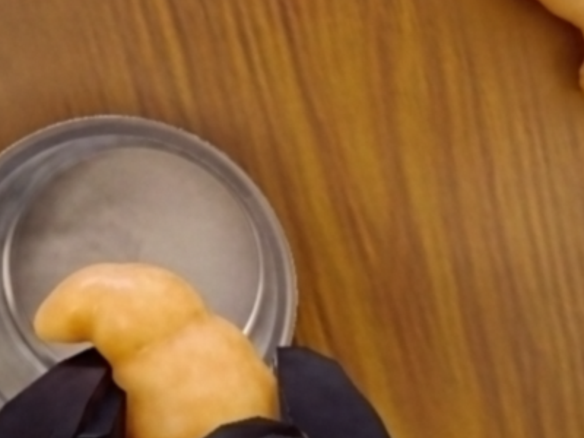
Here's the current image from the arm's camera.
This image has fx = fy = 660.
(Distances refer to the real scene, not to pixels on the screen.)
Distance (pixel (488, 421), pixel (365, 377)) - 4.3 centimetres
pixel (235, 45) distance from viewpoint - 19.9 centimetres
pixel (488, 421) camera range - 22.5 centimetres
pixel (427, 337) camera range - 21.9 centimetres
